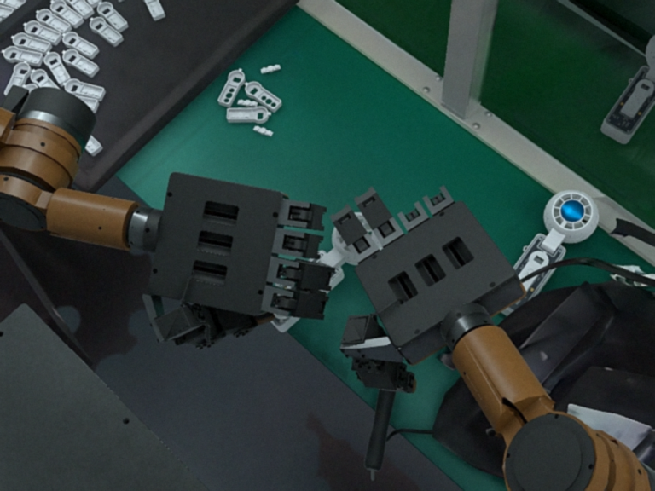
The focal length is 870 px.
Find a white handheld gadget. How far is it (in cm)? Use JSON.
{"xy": [565, 214], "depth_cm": 99.9}
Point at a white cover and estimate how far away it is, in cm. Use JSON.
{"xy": [237, 117], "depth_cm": 113.7}
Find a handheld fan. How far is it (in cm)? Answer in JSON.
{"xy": [617, 118], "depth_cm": 109.5}
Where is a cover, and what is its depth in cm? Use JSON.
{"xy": [87, 66], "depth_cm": 117.2}
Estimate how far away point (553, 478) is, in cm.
63.4
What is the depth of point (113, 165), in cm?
110.0
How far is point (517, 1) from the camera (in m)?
1.213
